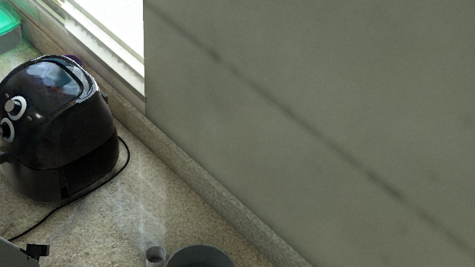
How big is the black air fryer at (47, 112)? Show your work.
Real size: about 35.5 cm
Endpoints: (10, 71), (106, 175)
Apparent size = sqrt((106 - 10)^2 + (175 - 71)^2) = 142 px
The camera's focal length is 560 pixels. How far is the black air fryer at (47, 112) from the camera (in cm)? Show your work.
Distance from the camera = focal length * real size / apparent size = 560 * 35.5 / 142 = 140.0 cm
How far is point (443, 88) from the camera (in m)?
0.831
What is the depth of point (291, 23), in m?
0.993
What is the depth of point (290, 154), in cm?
118.4
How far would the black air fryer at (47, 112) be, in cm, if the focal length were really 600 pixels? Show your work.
Distance from the camera = focal length * real size / apparent size = 600 * 35.5 / 142 = 150.0 cm
